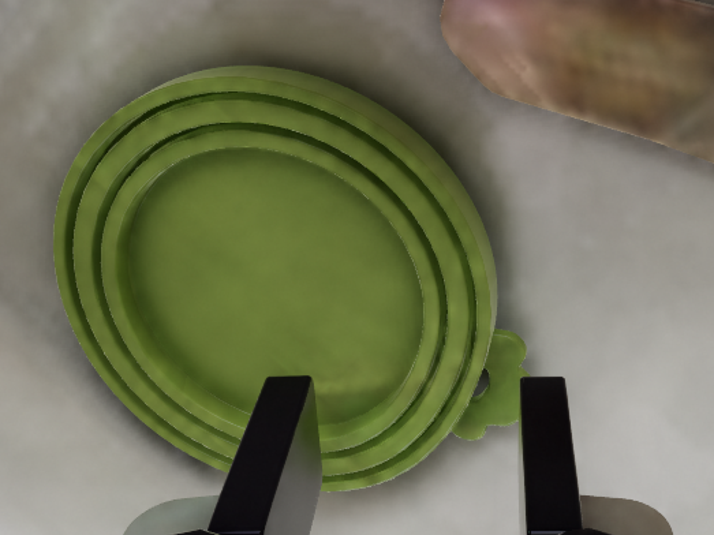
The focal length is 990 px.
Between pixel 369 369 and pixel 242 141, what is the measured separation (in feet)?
0.183

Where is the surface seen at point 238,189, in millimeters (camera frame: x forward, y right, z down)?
(202, -23, -16)

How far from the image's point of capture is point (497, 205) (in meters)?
0.191

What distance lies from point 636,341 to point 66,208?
0.119m

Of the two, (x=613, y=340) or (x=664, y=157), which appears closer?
(x=664, y=157)

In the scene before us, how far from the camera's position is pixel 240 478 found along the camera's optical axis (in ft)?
0.442

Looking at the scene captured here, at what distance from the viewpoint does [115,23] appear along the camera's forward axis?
7.77 inches

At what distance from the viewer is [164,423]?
0.230 metres

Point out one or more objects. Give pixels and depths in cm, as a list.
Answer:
- green lid (257, 201): 20.2 cm

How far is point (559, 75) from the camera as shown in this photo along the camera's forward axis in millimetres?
171

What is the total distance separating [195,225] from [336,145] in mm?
40

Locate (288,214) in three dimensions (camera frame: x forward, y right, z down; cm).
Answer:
(20.1, -1.3, -1.1)

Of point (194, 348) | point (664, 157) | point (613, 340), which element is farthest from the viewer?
point (194, 348)

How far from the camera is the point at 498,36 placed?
171mm

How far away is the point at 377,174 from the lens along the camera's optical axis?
0.185 meters

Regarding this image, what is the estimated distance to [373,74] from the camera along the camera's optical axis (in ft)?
0.611

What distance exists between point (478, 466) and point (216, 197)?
8.3 cm

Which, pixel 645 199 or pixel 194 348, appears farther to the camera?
pixel 194 348
